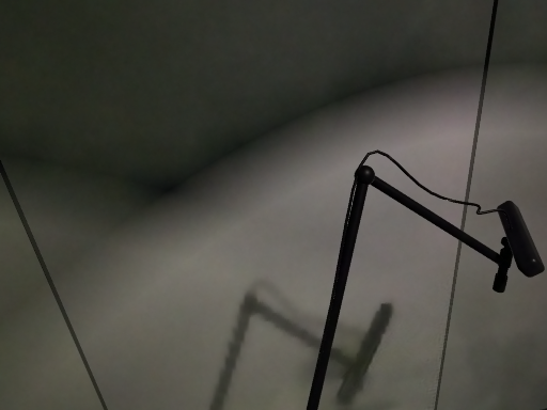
Prompt: ok so the spot at x=151, y=391 and the spot at x=515, y=96, which one is further away from the camera in this shot
Use a full sentence.
Response: From the camera's viewpoint, the farther of the spot at x=151, y=391 and the spot at x=515, y=96 is the spot at x=151, y=391.

Prompt: Compare the depth of the spot at x=322, y=403 and the spot at x=259, y=279; which is closer to the camera? Use a full sentence.
Response: Weighing the spot at x=322, y=403 against the spot at x=259, y=279 for camera distance, the nearer is the spot at x=259, y=279.

Prompt: The spot at x=481, y=406 — depth? In cm, please. Use a full sentence.
Response: Relative to the camera, the spot at x=481, y=406 sits at a depth of 168.0 centimeters.

Prompt: Which is at a greater distance from the camera, the spot at x=168, y=175 or the spot at x=284, y=246? Use a full sentence.
Response: Given the spot at x=168, y=175 and the spot at x=284, y=246, the farther one from the lens is the spot at x=284, y=246.

Prompt: Measure how far the spot at x=322, y=403 and the spot at x=168, y=175 are from each other. In cm, please. Use a full sentence.
Response: The real-world distance between the spot at x=322, y=403 and the spot at x=168, y=175 is approximately 105.8 centimeters.

